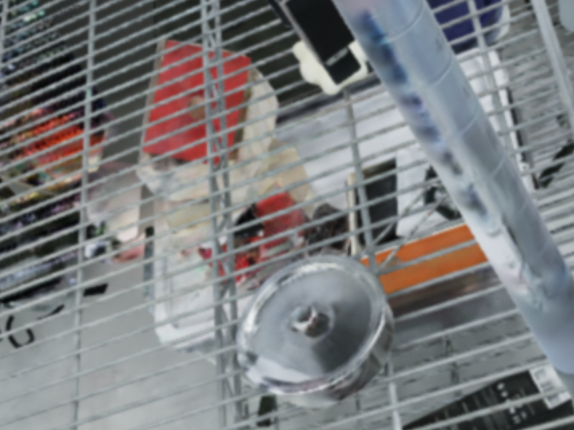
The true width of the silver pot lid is 100mm.
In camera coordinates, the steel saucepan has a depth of 777mm.
